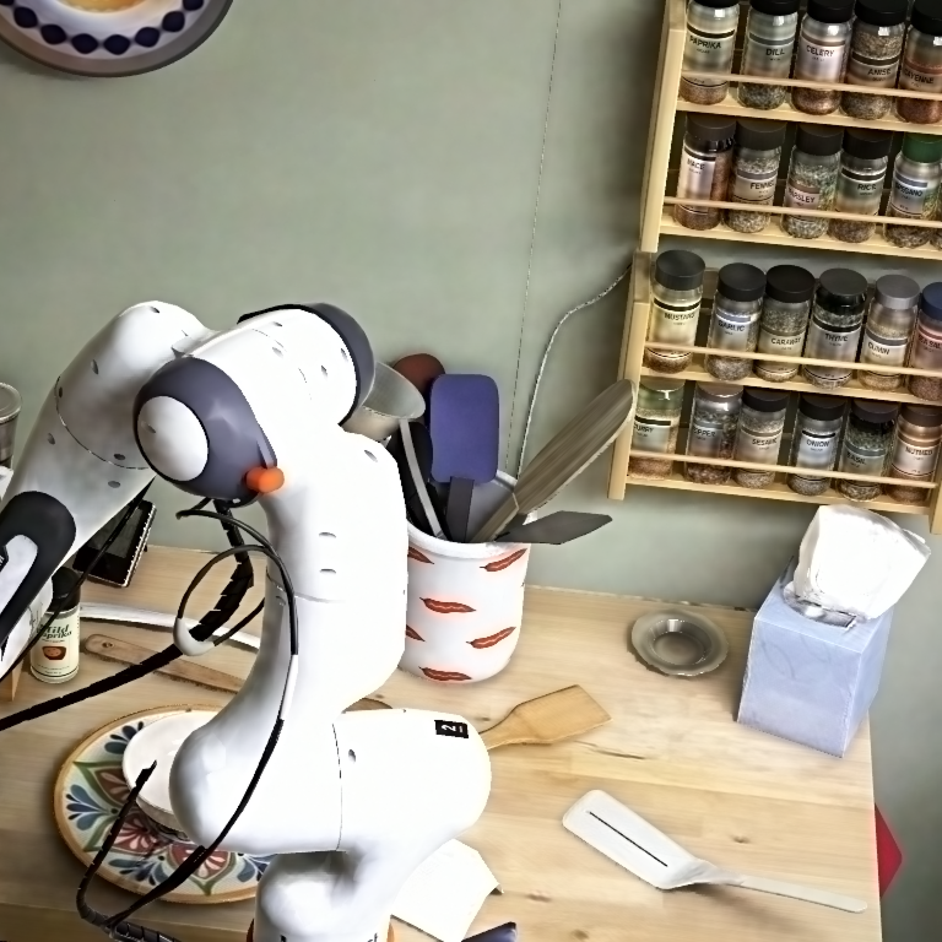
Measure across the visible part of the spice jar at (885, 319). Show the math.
Actual span: about 4.4 cm
Edge pixels: (867, 316), (914, 325)
Apparent span = sqrt((914 - 867)^2 + (325 - 316)^2) = 48 px
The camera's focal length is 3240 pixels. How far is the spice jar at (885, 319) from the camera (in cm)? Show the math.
Distance = focal length * actual span / apparent span = 3240 * 4.4 / 48 = 297.0 cm
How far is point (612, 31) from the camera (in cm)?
292.6
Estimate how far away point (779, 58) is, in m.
2.84
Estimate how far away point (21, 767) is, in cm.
305.2
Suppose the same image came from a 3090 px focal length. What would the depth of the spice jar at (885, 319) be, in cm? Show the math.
Distance = focal length * actual span / apparent span = 3090 * 4.4 / 48 = 283.3 cm
